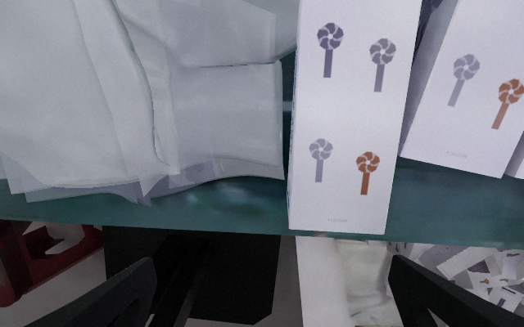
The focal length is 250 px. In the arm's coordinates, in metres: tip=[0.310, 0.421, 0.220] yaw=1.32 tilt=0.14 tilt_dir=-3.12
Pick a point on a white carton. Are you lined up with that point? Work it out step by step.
White carton: pixel (343, 87)
Going straight down, the gripper lands at: (273, 166)
Offset right in the picture: about 0.046 m
Offset up in the picture: about 0.073 m
Picture right, in the arm's axes = (cos(yaw), sin(yaw)) = (cos(1.32), sin(1.32)) = (0.248, 0.969)
Picture up, in the arm's axes = (-sin(yaw), cos(yaw)) = (-0.969, 0.248)
Move = offset right * picture right + offset up * picture up = 0.046 * (0.248, 0.969) + 0.073 * (-0.969, 0.248) = (-0.059, 0.063) m
Goal = tip + move = (0.310, 0.421) + (-0.059, 0.063) = (0.251, 0.484) m
Distance to move = sqrt((-0.059)^2 + 0.063^2) = 0.086 m
Lined up (within 0.02 m)? 0.086 >= 0.02, so no
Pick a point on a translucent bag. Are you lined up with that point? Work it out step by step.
Translucent bag: pixel (33, 195)
Going straight down, the gripper lands at: (273, 166)
Offset right in the picture: about -0.248 m
Offset up in the picture: about -0.027 m
Picture right, in the arm's axes = (cos(yaw), sin(yaw)) = (cos(1.32), sin(1.32)) = (0.248, 0.969)
Picture up, in the arm's axes = (-sin(yaw), cos(yaw)) = (-0.969, 0.248)
Move = offset right * picture right + offset up * picture up = -0.248 * (0.248, 0.969) + (-0.027) * (-0.969, 0.248) = (-0.035, -0.247) m
Goal = tip + move = (0.310, 0.421) + (-0.035, -0.247) = (0.275, 0.174) m
Distance to move = sqrt((-0.035)^2 + (-0.247)^2) = 0.249 m
Lined up (within 0.02 m)? 0.249 >= 0.02, so no
